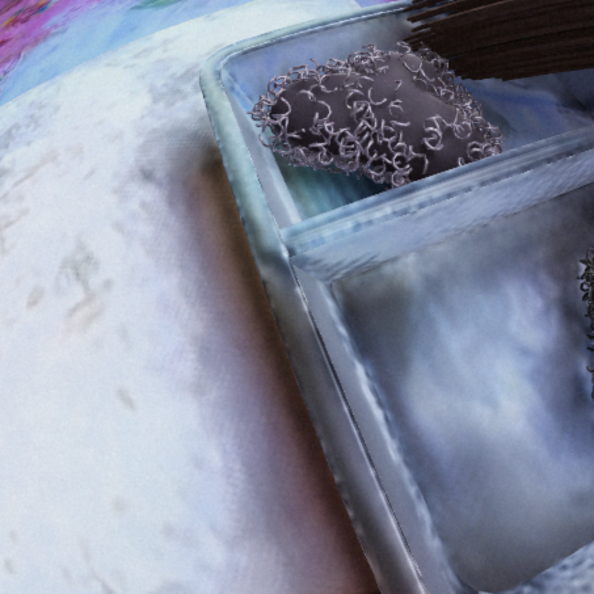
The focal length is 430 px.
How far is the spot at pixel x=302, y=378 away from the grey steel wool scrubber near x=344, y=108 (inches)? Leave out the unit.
3.2

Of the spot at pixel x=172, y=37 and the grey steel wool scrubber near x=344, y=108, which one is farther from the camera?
spot at pixel x=172, y=37

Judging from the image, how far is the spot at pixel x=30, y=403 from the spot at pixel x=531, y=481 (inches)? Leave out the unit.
6.1

